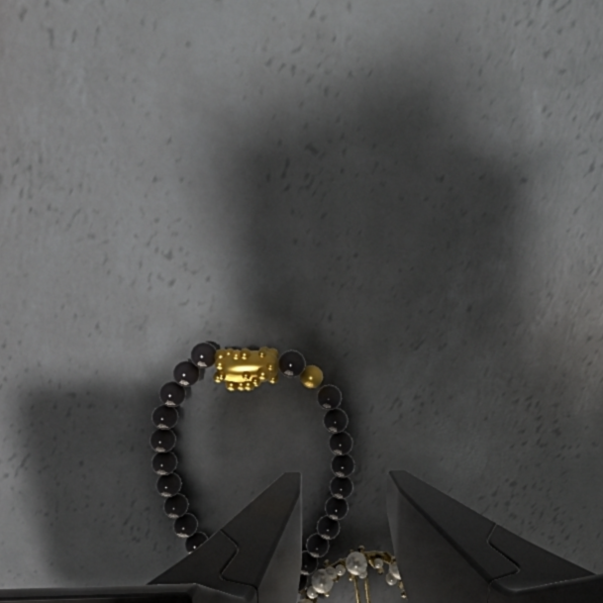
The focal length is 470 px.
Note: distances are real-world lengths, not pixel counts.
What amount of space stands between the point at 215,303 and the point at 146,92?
47mm

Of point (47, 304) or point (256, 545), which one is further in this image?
point (47, 304)

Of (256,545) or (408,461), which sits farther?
(408,461)

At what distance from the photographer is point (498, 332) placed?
0.385 feet

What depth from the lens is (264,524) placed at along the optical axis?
7.4cm

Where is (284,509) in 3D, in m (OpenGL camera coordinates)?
(-0.003, -0.038, -0.081)

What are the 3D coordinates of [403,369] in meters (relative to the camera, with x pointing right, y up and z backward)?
(0.026, -0.018, -0.117)

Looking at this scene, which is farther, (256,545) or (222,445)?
(222,445)

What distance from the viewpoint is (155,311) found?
11.6 cm

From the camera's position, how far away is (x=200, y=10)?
0.355 feet

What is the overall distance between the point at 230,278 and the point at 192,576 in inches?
2.76

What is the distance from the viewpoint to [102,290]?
115mm

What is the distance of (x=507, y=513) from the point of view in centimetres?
12.4

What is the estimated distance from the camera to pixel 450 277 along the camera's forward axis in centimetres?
11.4

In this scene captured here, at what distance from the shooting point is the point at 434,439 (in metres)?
0.121

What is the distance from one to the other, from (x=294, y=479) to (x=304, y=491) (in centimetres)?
2.7

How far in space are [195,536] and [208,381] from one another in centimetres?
4.3
